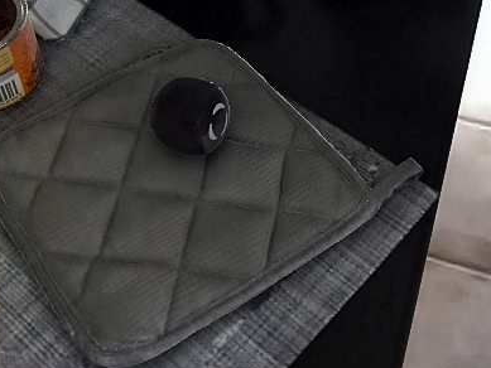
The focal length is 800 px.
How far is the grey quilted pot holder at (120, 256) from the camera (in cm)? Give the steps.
Physical size ≈ 21.6 cm
Opposite edges: (31, 273), (298, 112)
Apparent size = √((298 - 31)² + (273 - 112)²) = 312 px
Depth = focal length · physical size / apparent size = 800 · 21.6 / 312 = 55.4 cm
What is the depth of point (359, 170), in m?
0.554
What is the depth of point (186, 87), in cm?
53.9
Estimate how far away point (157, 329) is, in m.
0.478
